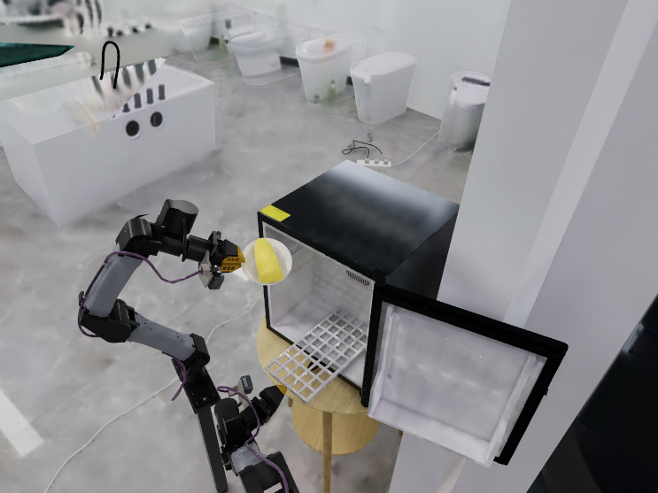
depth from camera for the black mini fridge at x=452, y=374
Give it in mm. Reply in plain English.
1107 millimetres, roughly.
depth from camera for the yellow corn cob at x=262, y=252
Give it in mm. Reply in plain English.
1147 millimetres, roughly.
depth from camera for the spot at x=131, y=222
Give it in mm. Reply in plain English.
1041 millimetres, roughly.
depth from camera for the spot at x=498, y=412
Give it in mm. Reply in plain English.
1111 millimetres, roughly.
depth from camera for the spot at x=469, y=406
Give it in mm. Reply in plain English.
1145 millimetres, roughly.
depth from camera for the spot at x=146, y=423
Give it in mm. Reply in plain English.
2071 millimetres, roughly.
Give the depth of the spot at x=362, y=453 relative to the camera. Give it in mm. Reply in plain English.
Estimated at 1996 millimetres.
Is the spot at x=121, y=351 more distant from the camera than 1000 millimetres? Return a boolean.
True
